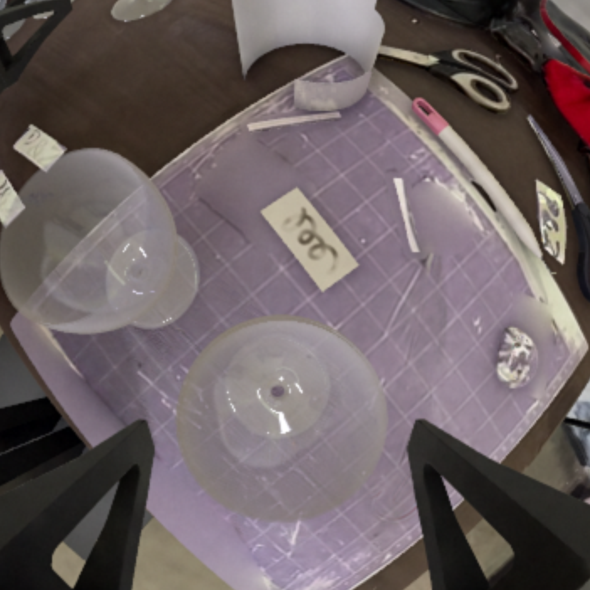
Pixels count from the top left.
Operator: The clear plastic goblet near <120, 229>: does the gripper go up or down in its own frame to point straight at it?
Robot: up
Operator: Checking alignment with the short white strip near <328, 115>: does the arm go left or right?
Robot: right
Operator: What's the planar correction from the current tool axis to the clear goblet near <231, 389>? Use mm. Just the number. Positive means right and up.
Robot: -25, -27
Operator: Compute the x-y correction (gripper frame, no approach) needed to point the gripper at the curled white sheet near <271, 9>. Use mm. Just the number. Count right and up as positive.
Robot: -5, 207
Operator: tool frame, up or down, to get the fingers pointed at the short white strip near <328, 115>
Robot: up
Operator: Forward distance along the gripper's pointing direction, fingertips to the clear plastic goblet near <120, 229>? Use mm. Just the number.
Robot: 106
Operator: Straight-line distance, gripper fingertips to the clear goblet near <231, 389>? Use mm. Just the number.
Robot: 73
